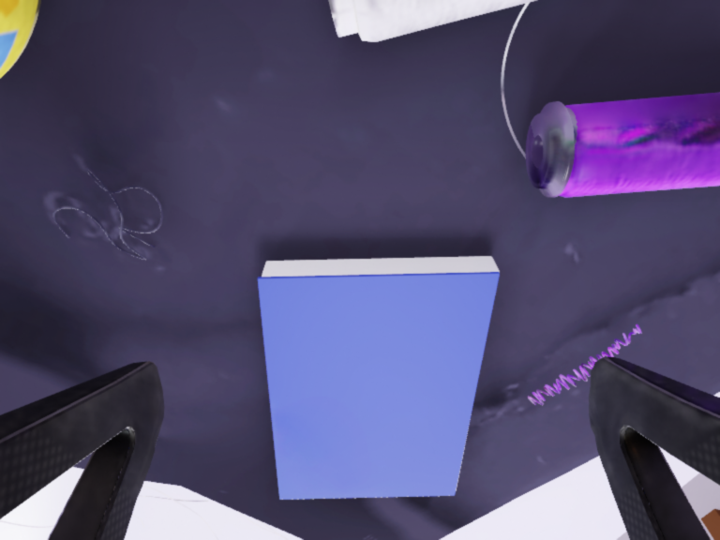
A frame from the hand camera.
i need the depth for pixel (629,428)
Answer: about 91 millimetres
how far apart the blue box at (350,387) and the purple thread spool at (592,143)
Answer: about 91 millimetres
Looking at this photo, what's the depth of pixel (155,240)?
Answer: about 128 millimetres
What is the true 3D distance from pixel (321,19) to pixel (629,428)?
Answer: about 102 millimetres
